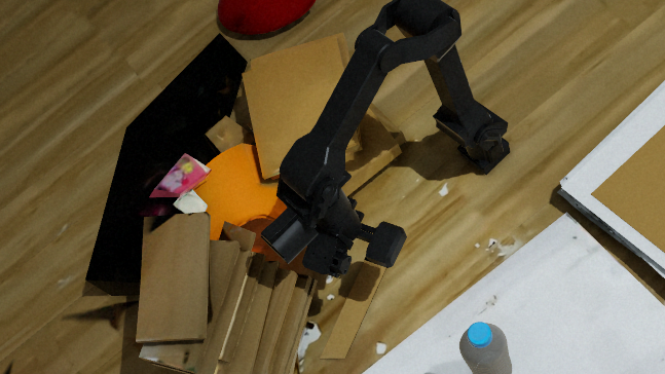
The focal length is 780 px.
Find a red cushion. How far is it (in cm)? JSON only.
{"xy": [254, 7], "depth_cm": 156.7}
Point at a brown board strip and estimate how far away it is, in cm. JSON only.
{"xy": [343, 325], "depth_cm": 131.6}
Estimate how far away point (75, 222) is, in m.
1.55
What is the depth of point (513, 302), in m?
1.25
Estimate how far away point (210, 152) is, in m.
1.50
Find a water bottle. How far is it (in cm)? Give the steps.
Pixel: (493, 370)
Edge pixels: (466, 363), (508, 349)
Span in pixels = sqrt((508 - 466)**2 + (363 - 349)**2) = 44 px
Actual span ~ 5.9 cm
Distance = focal length * actual span / span in pixels = 780 * 5.9 / 44 = 104.6 cm
